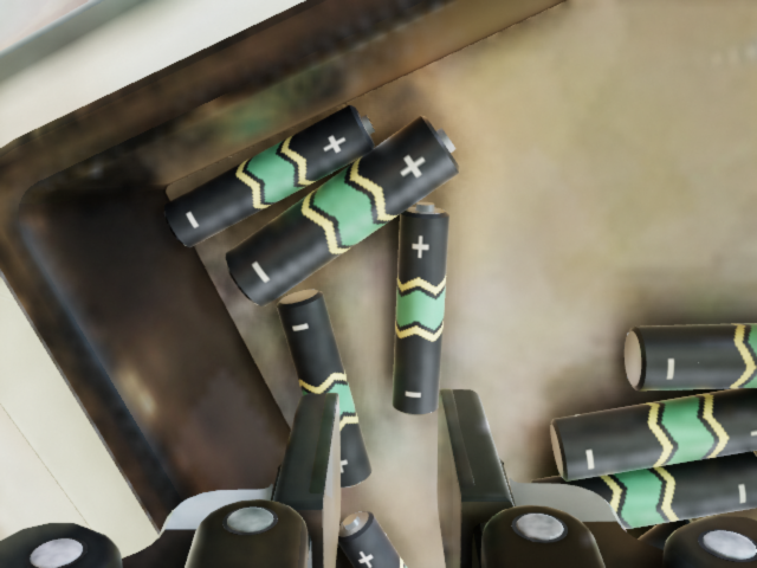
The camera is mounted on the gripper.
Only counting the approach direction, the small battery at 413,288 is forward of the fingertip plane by 1.3 inches.
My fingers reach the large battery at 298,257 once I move 0.7 inches left, 1.0 inches up and 1.1 inches forward.
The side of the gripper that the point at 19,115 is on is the left.
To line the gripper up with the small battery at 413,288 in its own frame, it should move 0.2 inches right and 0.7 inches up.
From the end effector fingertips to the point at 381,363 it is 1.7 inches.
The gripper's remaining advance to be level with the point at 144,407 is 0.2 inches.
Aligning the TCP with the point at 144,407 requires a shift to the left.
